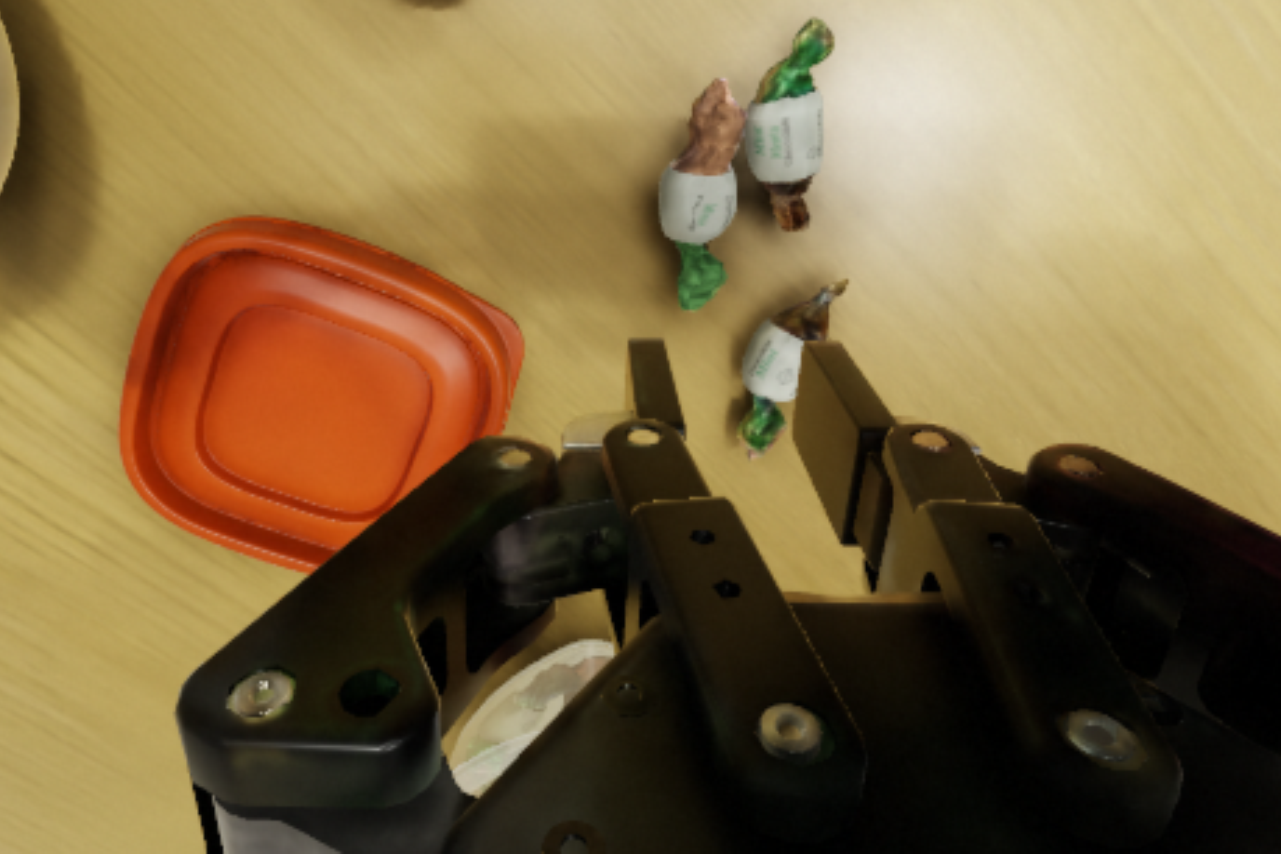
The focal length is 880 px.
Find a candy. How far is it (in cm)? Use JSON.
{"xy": [690, 196], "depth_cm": 23.6}
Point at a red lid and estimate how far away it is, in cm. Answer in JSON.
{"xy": [344, 417], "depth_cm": 27.4}
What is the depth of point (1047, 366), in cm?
27.5
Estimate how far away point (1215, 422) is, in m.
0.283
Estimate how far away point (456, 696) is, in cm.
10.9
